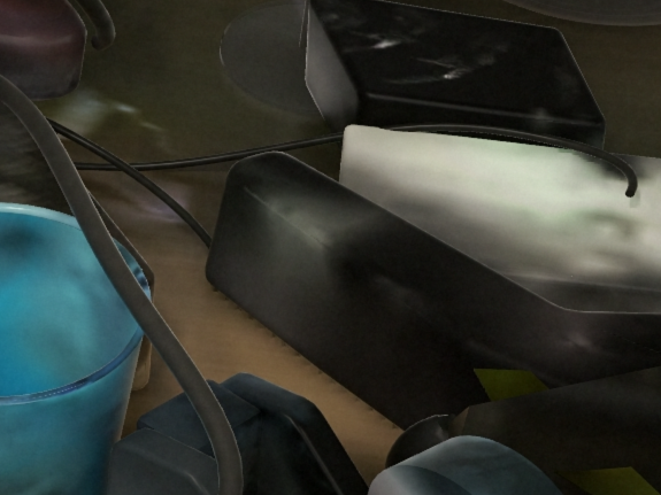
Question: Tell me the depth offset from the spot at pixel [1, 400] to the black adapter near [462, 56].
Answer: Behind the spot at pixel [1, 400], at a greater camera distance, sits the black adapter near [462, 56], by 229 mm.

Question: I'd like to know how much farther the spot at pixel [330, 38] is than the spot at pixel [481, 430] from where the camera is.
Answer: From the viewpoint, the spot at pixel [330, 38] is farther than the spot at pixel [481, 430] by approximately 192 mm.

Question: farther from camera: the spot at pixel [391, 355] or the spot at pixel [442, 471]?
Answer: Of the spot at pixel [391, 355] and the spot at pixel [442, 471], the more distant from the viewpoint is the spot at pixel [391, 355].

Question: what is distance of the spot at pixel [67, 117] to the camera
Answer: The camera is separated from the spot at pixel [67, 117] by 905 mm.

